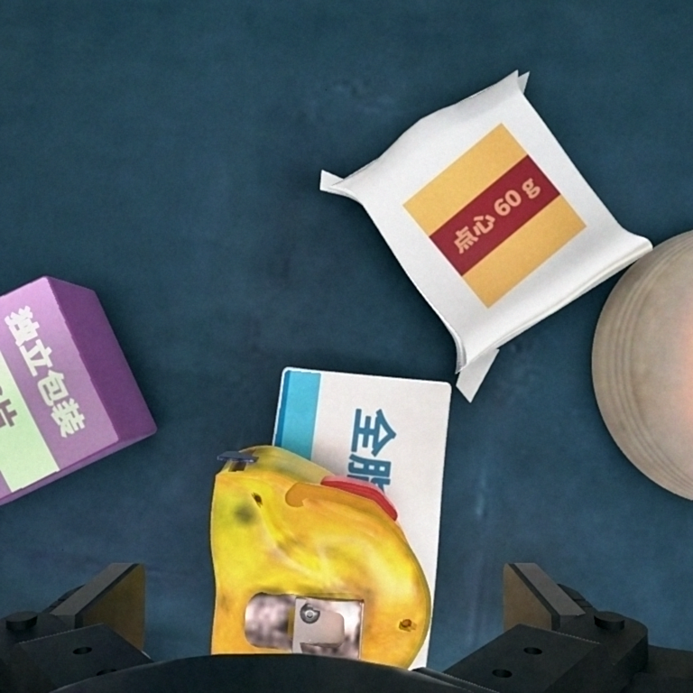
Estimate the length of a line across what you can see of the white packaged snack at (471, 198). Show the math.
True span ≈ 9.1 cm
Edges: (417, 121), (552, 312)
Apparent span = √((552 - 417)² + (312 - 121)²) = 234 px
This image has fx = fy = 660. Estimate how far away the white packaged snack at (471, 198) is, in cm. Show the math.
Depth = focal length · true span / apparent span = 660 · 9.1 / 234 = 25.7 cm
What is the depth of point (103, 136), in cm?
28.1
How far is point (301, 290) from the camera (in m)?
0.278
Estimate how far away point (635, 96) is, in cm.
28.1
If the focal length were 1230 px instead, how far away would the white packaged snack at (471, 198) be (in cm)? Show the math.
Depth = focal length · true span / apparent span = 1230 · 9.1 / 234 = 47.8 cm
